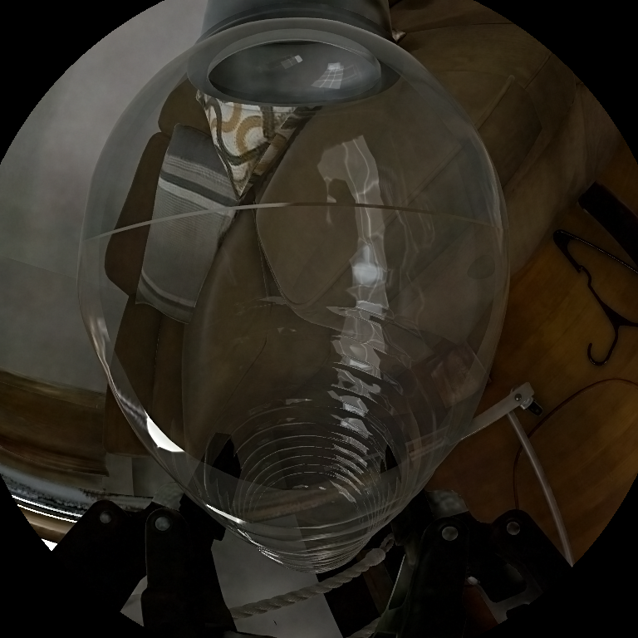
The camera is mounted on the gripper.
The depth of the point at (492, 391) is 42 cm.
Of the hanger at (561, 236) and the clear plastic bottle at (175, 336), the one nearer the lens is the clear plastic bottle.
Measured from the camera, the twisted cord at (365, 563) is 14 cm away.
Measured in 3D, the distance from the clear plastic bottle at (175, 336) to the point at (520, 320) is 59 cm.
The point at (552, 449) is at a depth of 27 cm.
Measured from the camera, the point at (453, 483) is 42 cm away.
